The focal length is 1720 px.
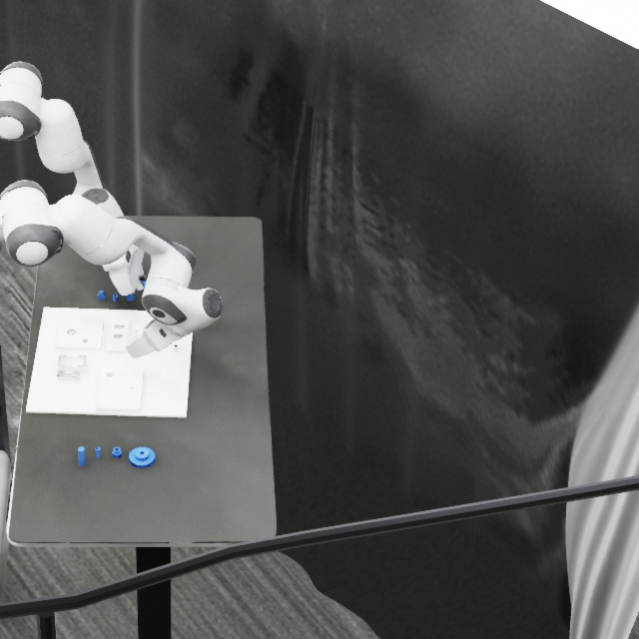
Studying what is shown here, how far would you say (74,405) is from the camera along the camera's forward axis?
4.147 m

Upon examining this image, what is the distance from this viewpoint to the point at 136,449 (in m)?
4.040

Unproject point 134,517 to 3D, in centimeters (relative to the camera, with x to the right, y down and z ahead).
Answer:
(-41.9, 44.8, 389.0)

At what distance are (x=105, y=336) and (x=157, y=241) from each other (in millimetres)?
494

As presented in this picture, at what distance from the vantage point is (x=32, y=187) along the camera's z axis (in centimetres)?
376.1

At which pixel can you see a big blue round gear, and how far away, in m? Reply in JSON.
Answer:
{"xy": [148, 454], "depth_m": 4.015}

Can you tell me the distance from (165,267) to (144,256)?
66.0 cm

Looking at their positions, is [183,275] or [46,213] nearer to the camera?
[46,213]

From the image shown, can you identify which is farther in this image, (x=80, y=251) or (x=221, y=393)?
(x=221, y=393)

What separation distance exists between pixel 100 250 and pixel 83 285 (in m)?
0.747

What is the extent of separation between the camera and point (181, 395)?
4.194 meters

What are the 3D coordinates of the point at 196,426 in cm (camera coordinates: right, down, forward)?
(-29.6, 25.7, 412.3)

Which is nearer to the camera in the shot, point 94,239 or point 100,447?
point 94,239

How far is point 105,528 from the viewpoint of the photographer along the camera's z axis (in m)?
3.861

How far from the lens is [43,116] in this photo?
158.92 inches

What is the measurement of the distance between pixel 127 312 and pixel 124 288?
14.5 cm

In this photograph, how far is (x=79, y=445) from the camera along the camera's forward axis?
13.302 ft

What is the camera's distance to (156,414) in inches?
162.94
